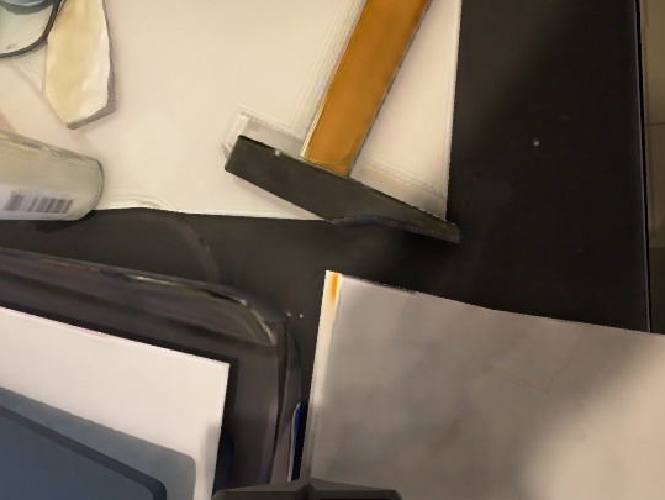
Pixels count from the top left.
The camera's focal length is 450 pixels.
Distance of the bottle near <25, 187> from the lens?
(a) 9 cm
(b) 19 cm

b

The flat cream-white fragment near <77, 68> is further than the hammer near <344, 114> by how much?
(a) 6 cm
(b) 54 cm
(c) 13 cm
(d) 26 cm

a

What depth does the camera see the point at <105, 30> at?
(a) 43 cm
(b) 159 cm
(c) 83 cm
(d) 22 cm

d

